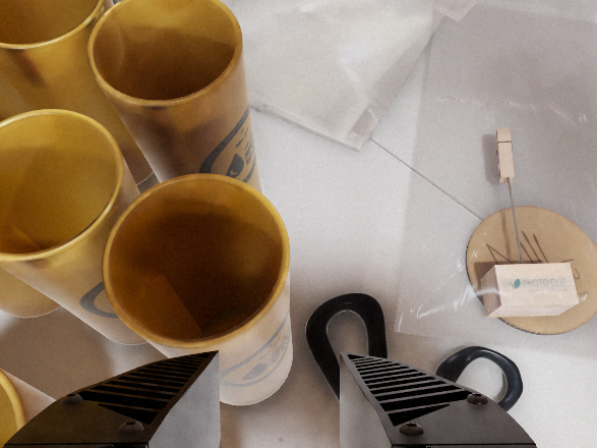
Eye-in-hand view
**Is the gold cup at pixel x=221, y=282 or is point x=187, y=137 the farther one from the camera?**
the gold cup at pixel x=221, y=282

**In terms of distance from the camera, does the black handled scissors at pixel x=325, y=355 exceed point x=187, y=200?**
yes

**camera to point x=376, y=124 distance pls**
39.0 centimetres

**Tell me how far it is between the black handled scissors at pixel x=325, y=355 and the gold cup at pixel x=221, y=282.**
7.0 centimetres

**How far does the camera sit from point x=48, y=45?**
24.7 centimetres

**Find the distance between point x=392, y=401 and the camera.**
10.9 centimetres

